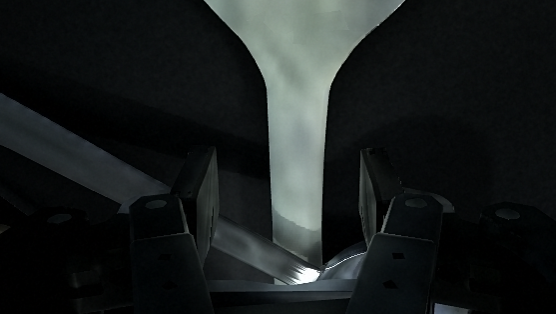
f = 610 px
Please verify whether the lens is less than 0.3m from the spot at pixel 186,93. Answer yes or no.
yes
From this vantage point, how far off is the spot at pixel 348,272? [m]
0.251
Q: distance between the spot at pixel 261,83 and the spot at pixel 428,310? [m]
0.134
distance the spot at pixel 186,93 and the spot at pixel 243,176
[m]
0.040
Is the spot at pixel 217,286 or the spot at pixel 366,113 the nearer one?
spot at pixel 217,286
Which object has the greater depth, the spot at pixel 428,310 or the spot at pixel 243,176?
spot at pixel 243,176
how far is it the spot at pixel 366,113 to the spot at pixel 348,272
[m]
0.067
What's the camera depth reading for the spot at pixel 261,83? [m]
0.229
